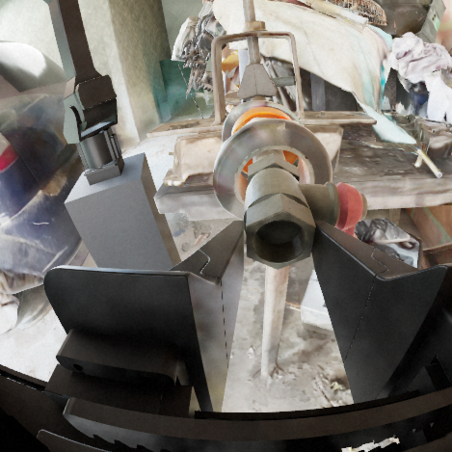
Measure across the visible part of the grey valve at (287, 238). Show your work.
Actual span ≈ 4.1 cm
Edge pixels: (275, 269), (310, 184)
Span in the image = √((310 - 275)² + (269 - 184)²) = 92 px
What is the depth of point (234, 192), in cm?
17.3
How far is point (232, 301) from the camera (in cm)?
8.1
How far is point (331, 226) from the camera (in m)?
0.101
